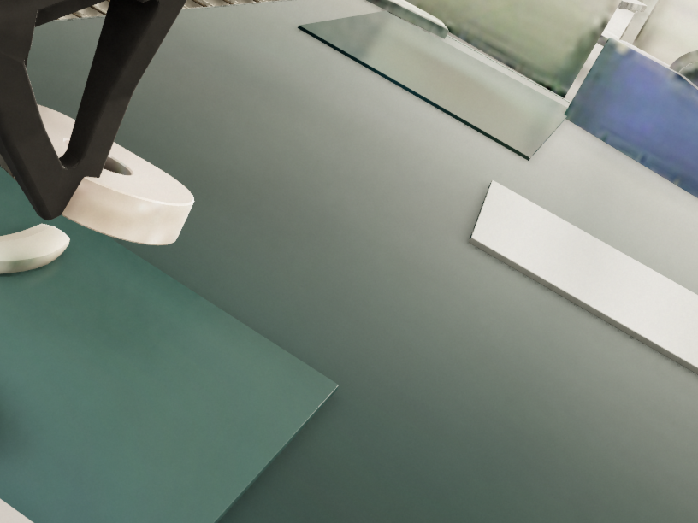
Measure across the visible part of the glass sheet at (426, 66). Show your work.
Real size ≈ 24.4 cm
Edges: (340, 18), (550, 135)
Size in pixels = sqrt((550 - 340)^2 + (135 - 18)^2) = 240 px
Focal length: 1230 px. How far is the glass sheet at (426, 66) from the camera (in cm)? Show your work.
Distance from the camera = focal length * real size / size in pixels = 1230 * 24.4 / 240 = 125.0 cm
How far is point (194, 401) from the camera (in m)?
0.405
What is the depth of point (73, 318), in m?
0.418
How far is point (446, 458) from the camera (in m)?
0.462
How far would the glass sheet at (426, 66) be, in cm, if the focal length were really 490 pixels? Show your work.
Distance from the camera = focal length * real size / size in pixels = 490 * 24.4 / 240 = 49.8 cm
